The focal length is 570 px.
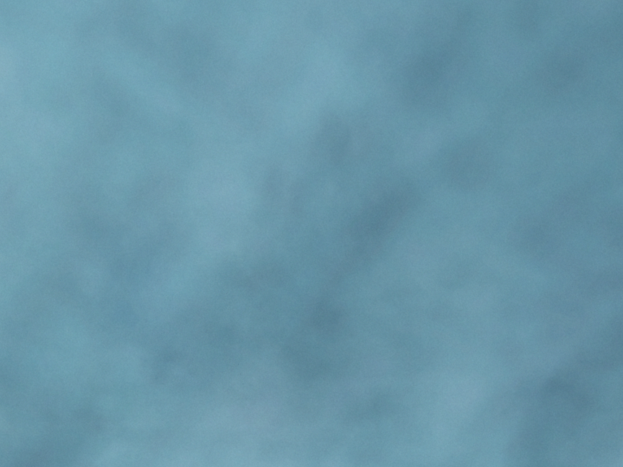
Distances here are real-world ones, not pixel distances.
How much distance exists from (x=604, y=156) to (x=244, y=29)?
0.056m

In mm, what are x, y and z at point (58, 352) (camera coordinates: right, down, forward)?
(-42, 20, 91)

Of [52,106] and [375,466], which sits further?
[375,466]

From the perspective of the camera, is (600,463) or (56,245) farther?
(600,463)

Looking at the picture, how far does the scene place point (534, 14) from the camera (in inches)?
3.21

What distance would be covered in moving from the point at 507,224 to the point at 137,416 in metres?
0.070

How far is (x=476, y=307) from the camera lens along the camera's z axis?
95mm

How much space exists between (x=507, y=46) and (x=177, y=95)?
47mm

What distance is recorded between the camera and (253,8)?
3.08 inches

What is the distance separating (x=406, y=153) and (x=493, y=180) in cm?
1.4

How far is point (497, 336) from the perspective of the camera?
9.6cm

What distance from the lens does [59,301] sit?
89 mm

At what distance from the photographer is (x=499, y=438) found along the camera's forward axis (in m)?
0.103

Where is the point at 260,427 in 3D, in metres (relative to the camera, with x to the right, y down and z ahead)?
(-0.009, 0.034, 0.099)

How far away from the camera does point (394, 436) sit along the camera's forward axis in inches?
3.98

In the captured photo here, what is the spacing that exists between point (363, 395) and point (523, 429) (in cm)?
3.0

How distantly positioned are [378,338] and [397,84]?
0.133 feet

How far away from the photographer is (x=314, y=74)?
0.081 metres

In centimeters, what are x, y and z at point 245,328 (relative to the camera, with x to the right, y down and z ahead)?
(-1.1, 1.6, 9.3)

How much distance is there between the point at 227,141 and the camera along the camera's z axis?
0.273 feet
